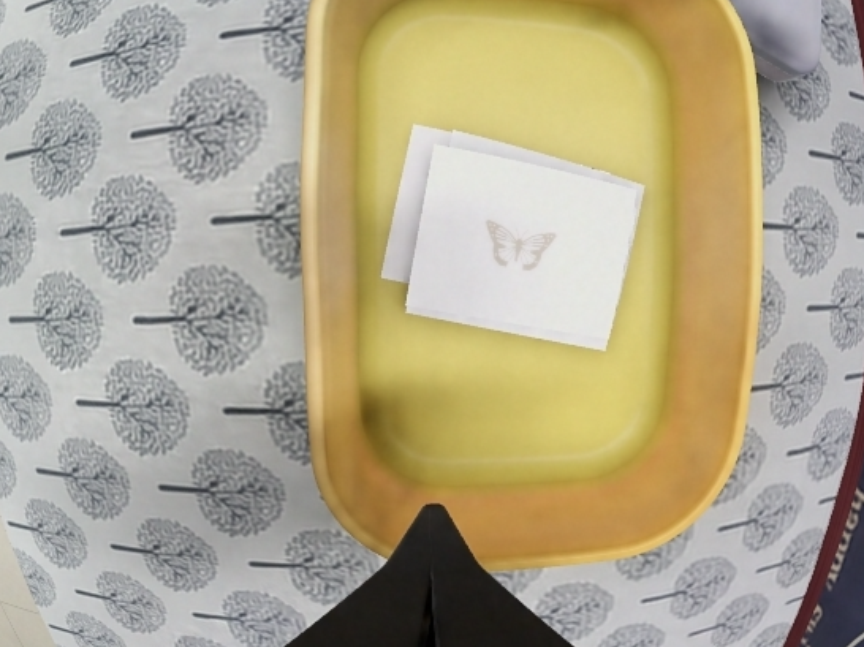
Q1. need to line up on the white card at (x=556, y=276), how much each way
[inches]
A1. 2.0 in right, 1.2 in up

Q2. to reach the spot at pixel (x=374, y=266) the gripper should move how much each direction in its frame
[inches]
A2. 1.0 in left, 1.3 in up, 4.8 in forward

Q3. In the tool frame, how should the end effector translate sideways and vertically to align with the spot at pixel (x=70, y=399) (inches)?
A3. 7.7 in left, 1.3 in down

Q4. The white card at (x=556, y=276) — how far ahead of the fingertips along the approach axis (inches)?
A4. 4.5 in

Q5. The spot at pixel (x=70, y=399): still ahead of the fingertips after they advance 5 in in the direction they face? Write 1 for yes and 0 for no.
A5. 0

